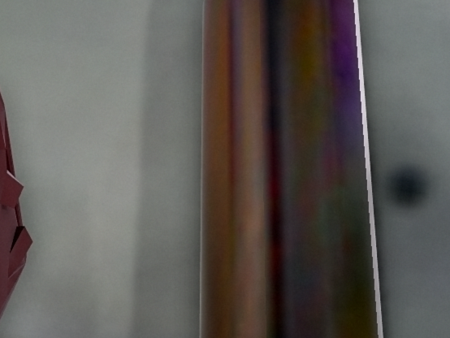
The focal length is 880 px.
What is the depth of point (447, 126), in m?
0.087
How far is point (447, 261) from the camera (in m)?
0.081
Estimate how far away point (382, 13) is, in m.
0.093
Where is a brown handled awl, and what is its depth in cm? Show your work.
Pixel: (278, 93)
Edges: (200, 249), (376, 249)
Size in pixels = 376 - 200 = 176 px
Actual size ~ 1.5 cm
Depth = focal length * actual size / size in pixels = 880 * 1.5 / 176 = 7.5 cm
